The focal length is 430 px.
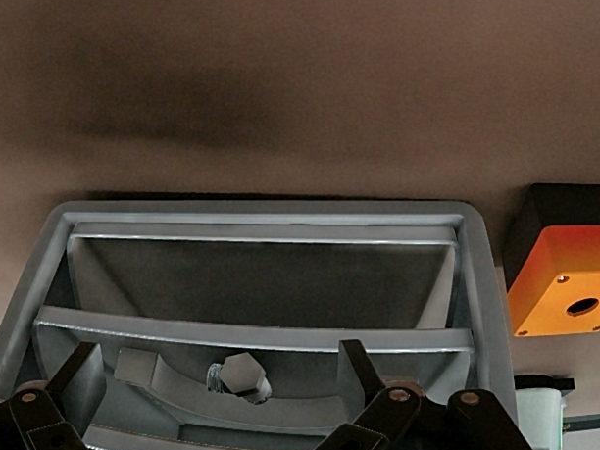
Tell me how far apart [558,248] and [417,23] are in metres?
0.137

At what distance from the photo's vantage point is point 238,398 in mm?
329

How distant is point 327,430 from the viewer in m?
0.443

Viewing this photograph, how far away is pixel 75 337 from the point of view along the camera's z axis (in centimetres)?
26.4

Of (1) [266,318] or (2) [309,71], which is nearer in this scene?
(2) [309,71]

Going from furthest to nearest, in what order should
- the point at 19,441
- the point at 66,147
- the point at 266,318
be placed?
the point at 266,318 → the point at 66,147 → the point at 19,441

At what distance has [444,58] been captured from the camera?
0.598 ft

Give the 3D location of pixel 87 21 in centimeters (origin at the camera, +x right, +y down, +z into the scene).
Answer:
(-10.1, -10.0, 17.6)

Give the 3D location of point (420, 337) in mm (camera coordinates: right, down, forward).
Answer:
(62, 57, 209)

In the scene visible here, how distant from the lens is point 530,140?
0.699 ft

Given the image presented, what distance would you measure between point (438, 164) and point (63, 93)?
219 mm

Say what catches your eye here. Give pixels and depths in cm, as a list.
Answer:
- silver metal fitting (251, 382): 23.4 cm

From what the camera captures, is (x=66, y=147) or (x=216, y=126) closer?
(x=216, y=126)

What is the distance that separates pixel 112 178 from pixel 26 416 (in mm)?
209

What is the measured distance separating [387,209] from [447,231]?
0.128 feet

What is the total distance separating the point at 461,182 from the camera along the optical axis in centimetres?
24.4

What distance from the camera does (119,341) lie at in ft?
0.846

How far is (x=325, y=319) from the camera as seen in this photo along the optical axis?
356 mm
